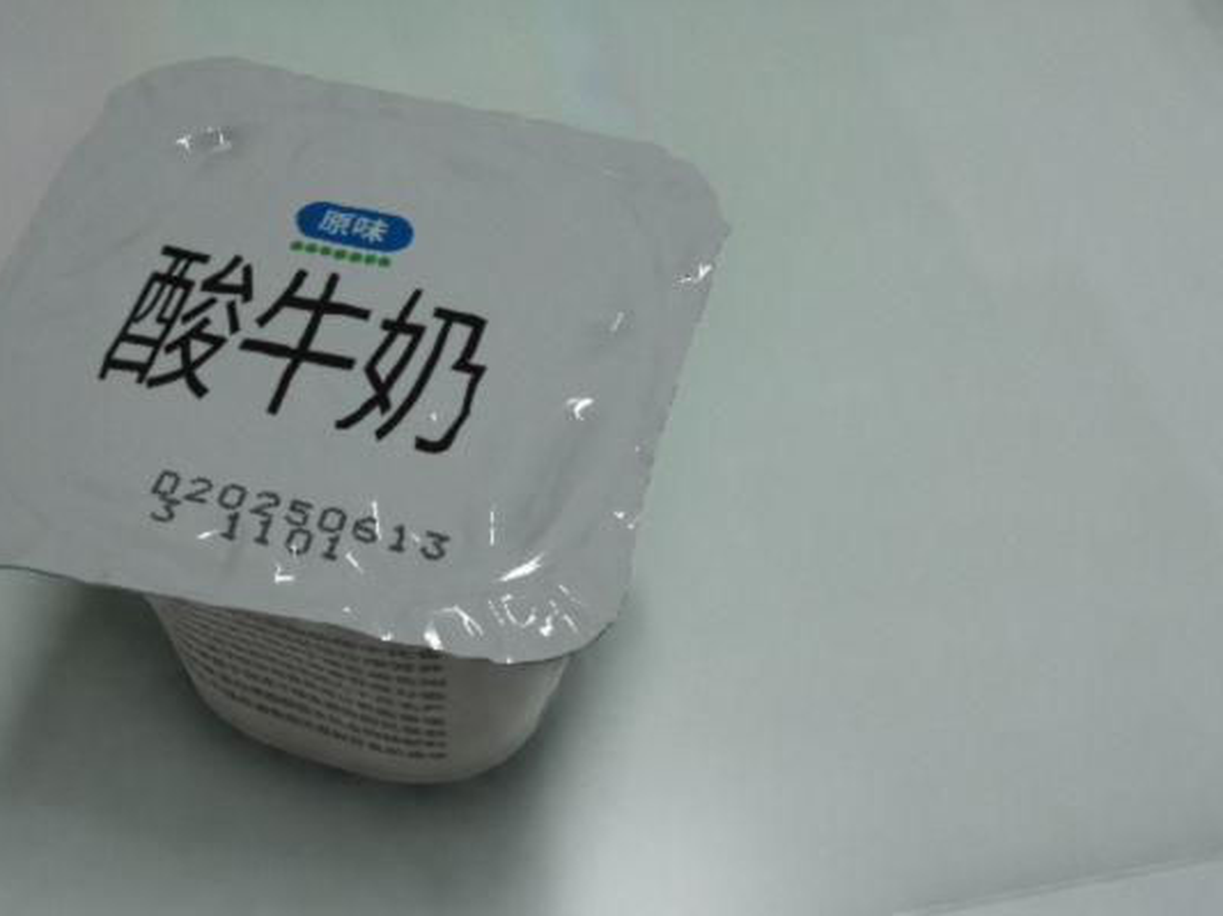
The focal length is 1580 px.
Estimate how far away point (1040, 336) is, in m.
0.224
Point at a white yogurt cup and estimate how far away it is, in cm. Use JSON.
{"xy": [393, 414], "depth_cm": 14.4}
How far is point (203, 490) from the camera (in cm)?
14.0
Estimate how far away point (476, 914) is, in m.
0.181
